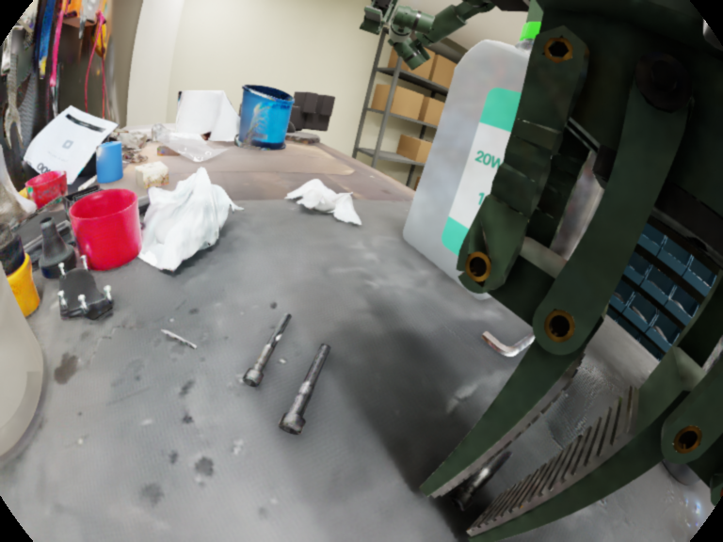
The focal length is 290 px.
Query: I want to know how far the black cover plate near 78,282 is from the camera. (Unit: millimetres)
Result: 119
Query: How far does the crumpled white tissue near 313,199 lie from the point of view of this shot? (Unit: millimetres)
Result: 277
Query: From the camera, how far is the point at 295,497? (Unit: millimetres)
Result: 76
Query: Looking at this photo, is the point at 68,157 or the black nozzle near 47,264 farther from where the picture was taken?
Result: point at 68,157
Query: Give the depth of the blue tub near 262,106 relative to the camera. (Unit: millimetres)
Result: 476
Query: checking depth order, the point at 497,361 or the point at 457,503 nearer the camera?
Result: point at 457,503
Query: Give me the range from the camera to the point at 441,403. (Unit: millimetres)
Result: 124
